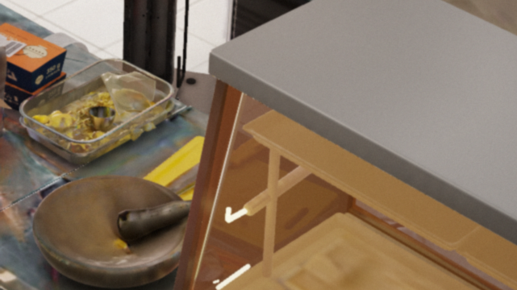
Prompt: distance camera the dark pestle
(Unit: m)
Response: 2.76

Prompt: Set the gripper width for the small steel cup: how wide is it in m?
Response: 0.05

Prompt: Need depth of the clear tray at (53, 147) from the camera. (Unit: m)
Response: 3.04

